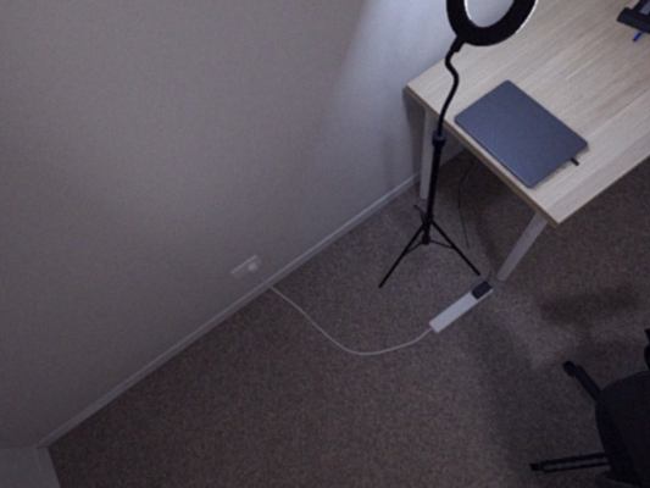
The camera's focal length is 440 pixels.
Query: the depth at pixel <562, 76> in feet? Digits only.
Result: 4.2
Query: the depth at pixel <134, 212> in feet? Digits only.
Result: 3.7
Query: the depth at pixel <487, 372> in feet? Digits only.
Result: 5.5
